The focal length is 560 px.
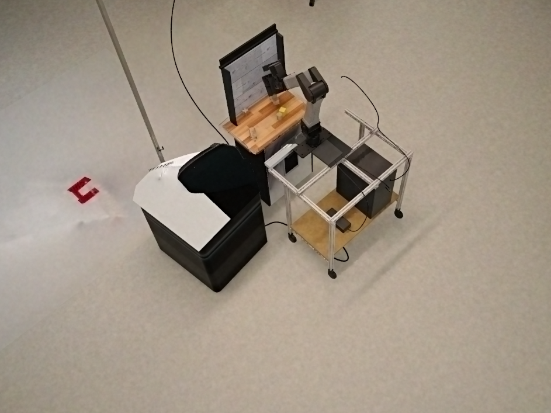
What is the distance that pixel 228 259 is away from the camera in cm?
275.4

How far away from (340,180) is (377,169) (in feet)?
0.82

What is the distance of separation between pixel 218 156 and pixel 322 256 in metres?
0.73

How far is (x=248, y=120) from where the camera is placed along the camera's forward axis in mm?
2797

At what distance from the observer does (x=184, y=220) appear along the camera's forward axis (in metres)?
2.56

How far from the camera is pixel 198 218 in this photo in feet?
8.39

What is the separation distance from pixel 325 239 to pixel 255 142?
60.5 centimetres

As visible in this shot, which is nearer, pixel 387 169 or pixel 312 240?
pixel 387 169

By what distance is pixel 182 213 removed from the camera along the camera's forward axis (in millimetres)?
2579

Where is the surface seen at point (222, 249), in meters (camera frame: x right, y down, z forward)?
(-0.250, 0.203, 2.642)

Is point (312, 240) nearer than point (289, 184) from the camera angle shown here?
No

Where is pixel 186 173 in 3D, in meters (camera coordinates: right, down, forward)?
(-0.417, -0.156, 2.612)

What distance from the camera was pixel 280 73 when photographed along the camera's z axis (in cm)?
254.5

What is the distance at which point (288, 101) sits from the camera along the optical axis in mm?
2847

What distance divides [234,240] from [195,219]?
23.6 centimetres

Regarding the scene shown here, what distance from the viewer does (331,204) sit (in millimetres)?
2929

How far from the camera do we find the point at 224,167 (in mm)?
2570

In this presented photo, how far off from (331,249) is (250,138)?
0.68 m

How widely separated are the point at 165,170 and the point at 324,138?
0.79m

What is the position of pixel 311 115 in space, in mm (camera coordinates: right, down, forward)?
(157, -400, 2437)

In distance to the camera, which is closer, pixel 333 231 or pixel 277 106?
pixel 333 231
